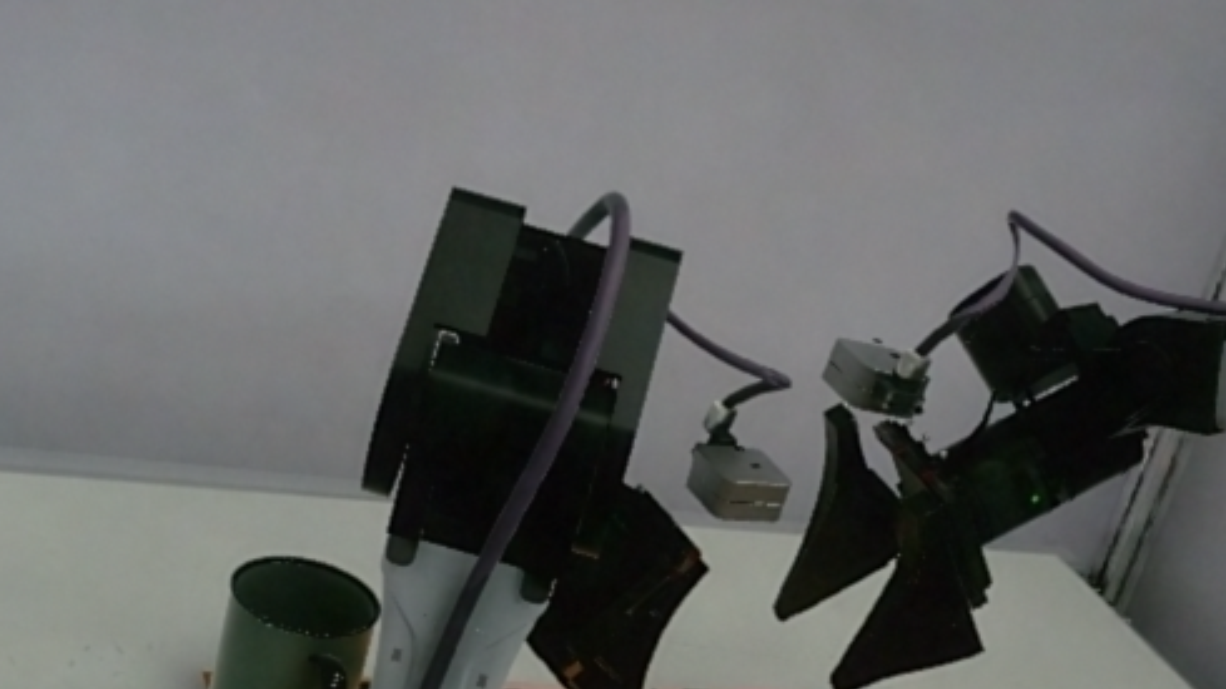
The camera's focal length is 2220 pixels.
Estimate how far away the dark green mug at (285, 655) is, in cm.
129.0
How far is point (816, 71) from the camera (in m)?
1.611
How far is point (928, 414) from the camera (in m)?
1.786
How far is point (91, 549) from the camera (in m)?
1.468
